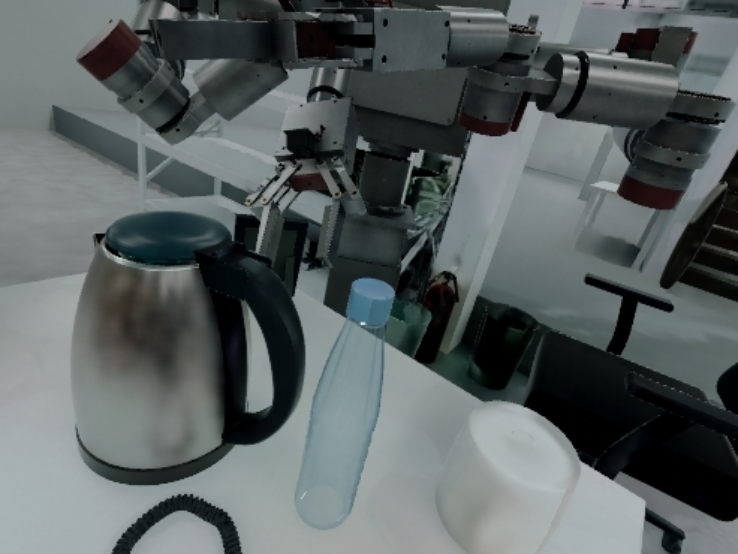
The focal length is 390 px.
**How far is the fire extinguisher at (442, 303) from me, looking through this camera, in millimetres?**
About 1820 mm.

**Identify whichever of the office chair at (629, 428) and the light blue bottle at (316, 491) lies farther from the camera.**
The office chair.

**Does the white paper roll at (517, 508) fall at a range of less than 200 mm from the camera?**
No.

**How much farther from the camera is the black bin at (490, 369) than the black coiled phone cord at (220, 515), in millimetres?**
About 1506 mm.

**Tell me how far into the scene point (476, 304) sits, measured from the camera. Answer in millimetres.**
About 2112 mm.

**Between point (404, 148) and the steel electric kettle at (157, 370), what's closest to the camera?**
The steel electric kettle at (157, 370).

**Does point (288, 38) appear deeper in the image than point (122, 99)?**
No.

**How far is point (288, 38) away from the light blue bottle at (316, 491), in millimetres?**
About 337 mm.

